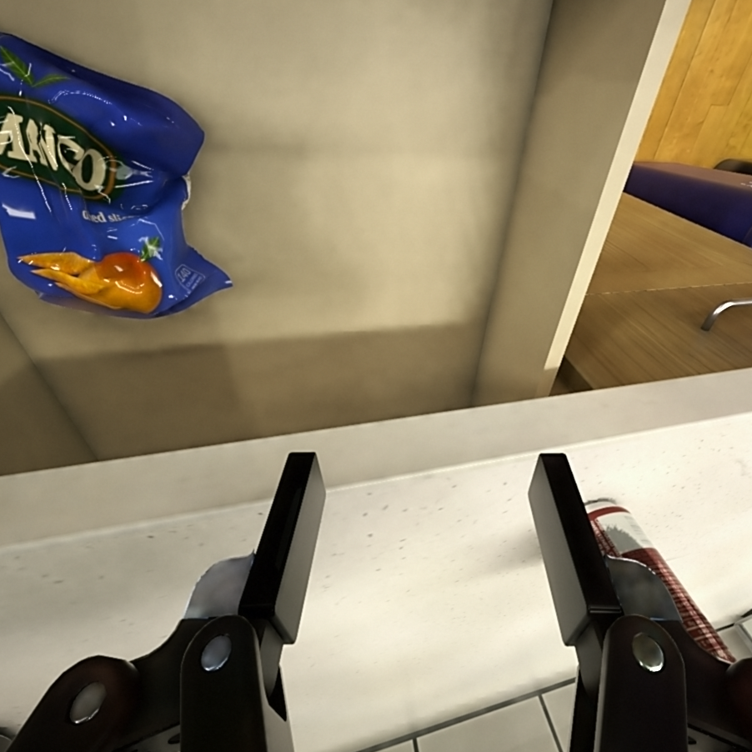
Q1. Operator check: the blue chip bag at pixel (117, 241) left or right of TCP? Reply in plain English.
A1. Hmm, left.

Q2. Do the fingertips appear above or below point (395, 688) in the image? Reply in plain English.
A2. The fingertips appear above point (395, 688) in the image.

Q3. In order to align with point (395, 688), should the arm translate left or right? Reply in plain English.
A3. Left for point (395, 688).

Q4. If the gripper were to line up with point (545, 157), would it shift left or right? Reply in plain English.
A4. I'm going with right.

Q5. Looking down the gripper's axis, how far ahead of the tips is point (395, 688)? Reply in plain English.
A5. Something like 0.032 m.

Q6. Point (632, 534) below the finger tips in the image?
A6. Yes.

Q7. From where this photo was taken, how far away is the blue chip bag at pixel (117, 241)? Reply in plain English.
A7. 0.183 m from the camera.

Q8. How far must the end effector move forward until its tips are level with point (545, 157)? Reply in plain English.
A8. 0.197 m along the approach axis.

